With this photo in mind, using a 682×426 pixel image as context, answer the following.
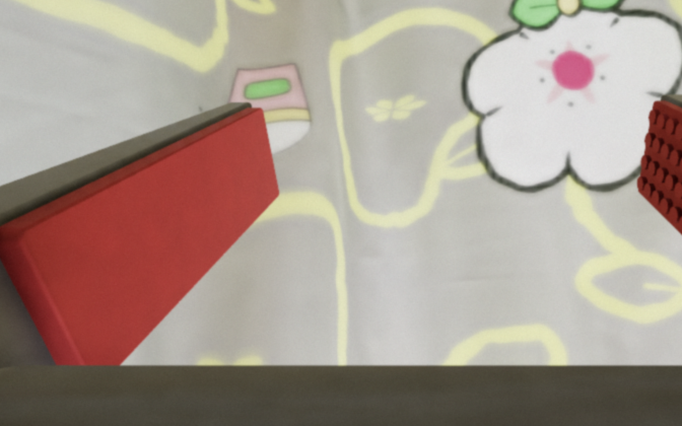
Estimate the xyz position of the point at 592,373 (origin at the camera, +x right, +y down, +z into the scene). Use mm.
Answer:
(14, 9, 20)

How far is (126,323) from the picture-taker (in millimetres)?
63

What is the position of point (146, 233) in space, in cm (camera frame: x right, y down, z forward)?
(-2.4, 0.2, 6.6)

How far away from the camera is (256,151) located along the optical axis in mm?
95

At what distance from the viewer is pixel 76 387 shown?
0.03m

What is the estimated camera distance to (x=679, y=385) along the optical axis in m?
0.02

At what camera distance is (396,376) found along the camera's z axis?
2.3cm

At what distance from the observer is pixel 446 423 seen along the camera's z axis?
0.065ft

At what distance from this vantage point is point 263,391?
0.02 m

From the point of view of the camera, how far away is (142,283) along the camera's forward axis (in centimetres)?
6.5

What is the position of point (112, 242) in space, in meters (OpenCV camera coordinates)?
(-0.026, 0.003, 0.060)

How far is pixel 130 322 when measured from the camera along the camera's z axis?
0.208ft
